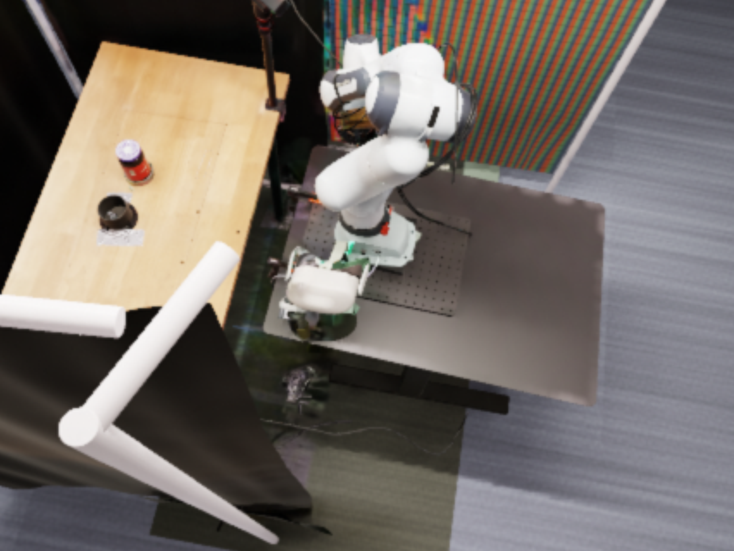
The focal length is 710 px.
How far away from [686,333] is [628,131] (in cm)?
96.5

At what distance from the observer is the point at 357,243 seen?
6.153 feet

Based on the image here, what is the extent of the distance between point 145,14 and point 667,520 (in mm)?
2480

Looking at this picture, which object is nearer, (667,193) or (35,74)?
(35,74)

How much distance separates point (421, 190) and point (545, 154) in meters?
0.955

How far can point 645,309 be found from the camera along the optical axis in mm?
2900

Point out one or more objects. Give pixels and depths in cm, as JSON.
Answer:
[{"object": "jar", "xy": [136, 167], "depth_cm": 195.6}, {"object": "white rounded casing", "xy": [314, 286], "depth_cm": 171.4}, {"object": "black holder", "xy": [119, 202], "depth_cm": 198.0}]

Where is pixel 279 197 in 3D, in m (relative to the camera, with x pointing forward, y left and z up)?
(2.767, 0.339, 0.306)

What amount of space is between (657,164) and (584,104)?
2.782 feet

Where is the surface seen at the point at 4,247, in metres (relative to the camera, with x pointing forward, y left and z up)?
(2.275, 1.160, 0.091)

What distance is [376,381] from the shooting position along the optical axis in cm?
262.7

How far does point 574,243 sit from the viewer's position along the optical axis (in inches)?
80.72

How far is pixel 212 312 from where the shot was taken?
2.096 feet

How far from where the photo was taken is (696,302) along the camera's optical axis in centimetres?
292.4

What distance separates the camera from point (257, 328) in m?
2.787

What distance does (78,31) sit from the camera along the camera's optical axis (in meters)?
2.215

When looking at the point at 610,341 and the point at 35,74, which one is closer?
the point at 35,74

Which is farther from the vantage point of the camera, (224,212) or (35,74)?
(35,74)
